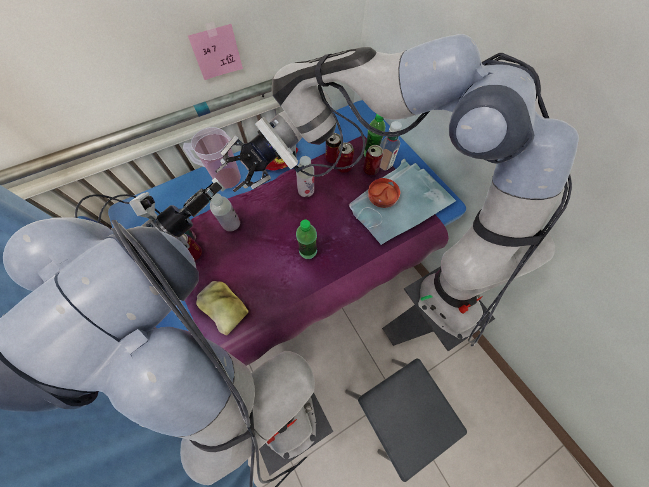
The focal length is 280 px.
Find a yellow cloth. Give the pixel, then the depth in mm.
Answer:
(227, 318), 871 mm

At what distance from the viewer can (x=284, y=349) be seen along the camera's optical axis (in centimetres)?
156.9

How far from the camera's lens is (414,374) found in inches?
43.71

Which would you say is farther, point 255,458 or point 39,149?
point 255,458

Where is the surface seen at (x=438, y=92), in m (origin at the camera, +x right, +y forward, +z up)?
(0.189, 0.467, 0.250)

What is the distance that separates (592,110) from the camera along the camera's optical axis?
2.145ft

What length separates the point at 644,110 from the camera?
584mm

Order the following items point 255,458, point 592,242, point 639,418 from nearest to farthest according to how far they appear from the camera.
point 592,242 < point 639,418 < point 255,458

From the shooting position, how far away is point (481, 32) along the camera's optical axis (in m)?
0.77

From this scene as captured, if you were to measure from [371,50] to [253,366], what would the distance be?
1.52 m

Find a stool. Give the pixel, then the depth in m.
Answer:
[412, 397], 1.077 m

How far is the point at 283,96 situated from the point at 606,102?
2.359 feet

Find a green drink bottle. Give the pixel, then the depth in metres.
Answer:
[310, 246], 0.905 metres

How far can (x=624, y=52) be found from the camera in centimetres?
56.5

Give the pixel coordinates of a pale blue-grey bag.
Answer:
[430,196]

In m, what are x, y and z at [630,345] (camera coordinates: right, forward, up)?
(0.940, 0.862, -0.314)

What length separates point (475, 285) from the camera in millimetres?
599

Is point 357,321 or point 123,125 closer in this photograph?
point 123,125

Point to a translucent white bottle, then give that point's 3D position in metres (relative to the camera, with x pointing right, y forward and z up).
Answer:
[228,218], at (-0.327, 0.956, 0.085)

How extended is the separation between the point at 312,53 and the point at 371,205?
2.115 ft

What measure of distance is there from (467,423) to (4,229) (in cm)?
189.9

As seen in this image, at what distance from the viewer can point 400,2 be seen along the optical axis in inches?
36.59

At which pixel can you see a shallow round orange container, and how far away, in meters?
[378, 191], 1.078 meters
